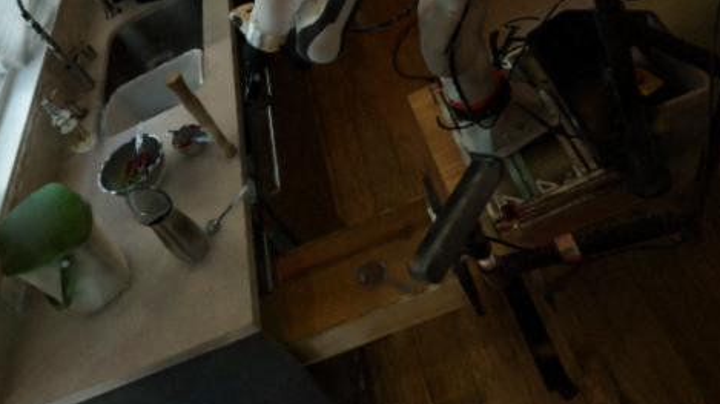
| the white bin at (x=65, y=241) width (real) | 0.19 m |
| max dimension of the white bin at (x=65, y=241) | 0.31 m |
